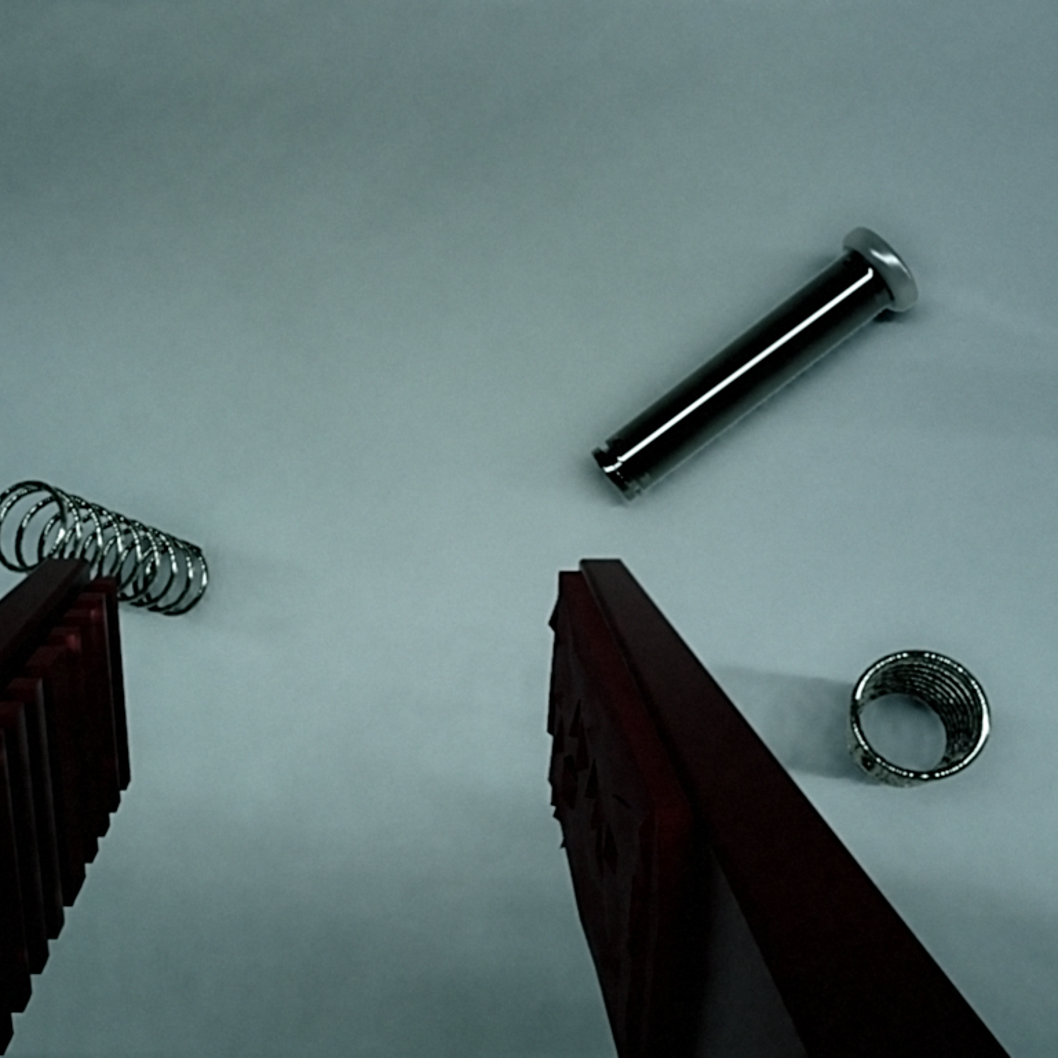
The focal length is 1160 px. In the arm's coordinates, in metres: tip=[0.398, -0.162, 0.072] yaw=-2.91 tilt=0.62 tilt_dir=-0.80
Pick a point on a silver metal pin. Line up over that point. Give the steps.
Silver metal pin: pixel (707, 415)
Going straight down, the gripper lands at: (577, 740)
Error right in the picture ≈ 0.027 m
Error up in the picture ≈ 0.054 m
Picture right, in the arm's axes = (cos(yaw), sin(yaw)) = (cos(-2.91), sin(-2.91)) = (-0.973, -0.230)
Picture up, in the arm's axes = (-sin(yaw), cos(yaw)) = (0.230, -0.973)
Move = error right × picture right + error up × picture up = 0.027 × (-0.973, -0.230) + 0.054 × (0.230, -0.973) = (-0.014, -0.059) m
New position = tip + move = (0.398, -0.162) + (-0.014, -0.059) = (0.384, -0.221) m
Distance to move = √((-0.014)² + (-0.059)²) = 0.061 m
Lined up to begin with (within 0.02 m)? 0.061 ≥ 0.02, so no
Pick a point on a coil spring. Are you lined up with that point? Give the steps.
Coil spring: pixel (73, 499)
Going straight down, the gripper lands at: (577, 740)
Error right in the picture ≈ -0.080 m
Error up in the picture ≈ 0.040 m
Picture right, in the arm's axes = (cos(yaw), sin(yaw)) = (cos(-2.91), sin(-2.91)) = (-0.973, -0.230)
Picture up, in the arm's axes = (-sin(yaw), cos(yaw)) = (0.230, -0.973)
Move = error right × picture right + error up × picture up = -0.080 × (-0.973, -0.230) + 0.040 × (0.230, -0.973) = (0.087, -0.021) m
New position = tip + move = (0.398, -0.162) + (0.087, -0.021) = (0.485, -0.183) m
Distance to move = √(0.087² + (-0.021)²) = 0.089 m
Lined up (within 0.02 m)? 0.089 ≥ 0.02, so no
